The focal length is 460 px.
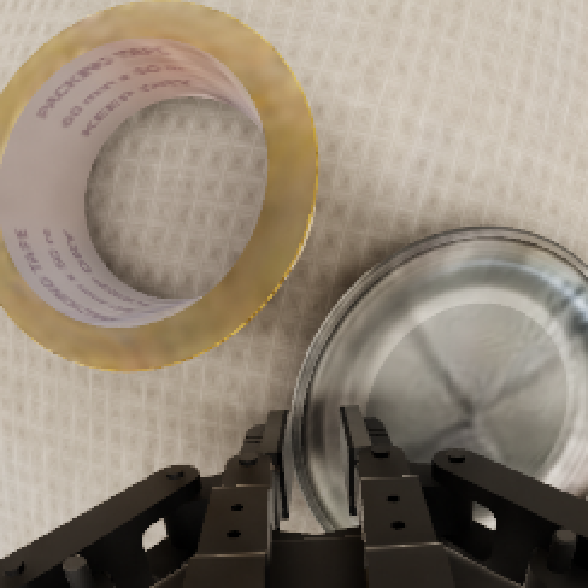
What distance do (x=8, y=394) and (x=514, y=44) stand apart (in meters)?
0.25

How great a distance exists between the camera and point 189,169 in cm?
15.8

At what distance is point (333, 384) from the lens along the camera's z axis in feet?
0.50

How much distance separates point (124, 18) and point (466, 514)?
153 mm

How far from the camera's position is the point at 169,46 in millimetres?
107

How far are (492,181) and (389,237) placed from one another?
45mm

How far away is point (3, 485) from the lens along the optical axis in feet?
0.58

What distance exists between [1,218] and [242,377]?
0.10m

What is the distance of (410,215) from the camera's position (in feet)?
0.52

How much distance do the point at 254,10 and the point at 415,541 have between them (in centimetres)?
17.3

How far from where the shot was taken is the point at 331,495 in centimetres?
15.3

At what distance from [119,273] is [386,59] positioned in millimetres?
124

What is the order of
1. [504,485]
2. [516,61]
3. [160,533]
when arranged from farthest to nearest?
[160,533], [516,61], [504,485]

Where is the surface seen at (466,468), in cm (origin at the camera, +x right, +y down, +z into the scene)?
(4.0, 4.0, 9.7)

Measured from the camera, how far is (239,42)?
10.1cm

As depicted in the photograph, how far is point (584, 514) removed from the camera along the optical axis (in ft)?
0.23

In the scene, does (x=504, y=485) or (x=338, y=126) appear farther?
(x=338, y=126)

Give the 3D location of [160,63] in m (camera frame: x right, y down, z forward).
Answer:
(-0.039, -0.068, 0.121)

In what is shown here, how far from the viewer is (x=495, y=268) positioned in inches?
5.95

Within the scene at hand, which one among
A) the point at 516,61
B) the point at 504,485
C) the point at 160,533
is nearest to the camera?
the point at 504,485

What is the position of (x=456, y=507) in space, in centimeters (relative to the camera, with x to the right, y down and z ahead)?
(3.9, 5.1, 9.8)

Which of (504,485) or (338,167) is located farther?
(338,167)

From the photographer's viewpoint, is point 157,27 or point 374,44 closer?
point 157,27
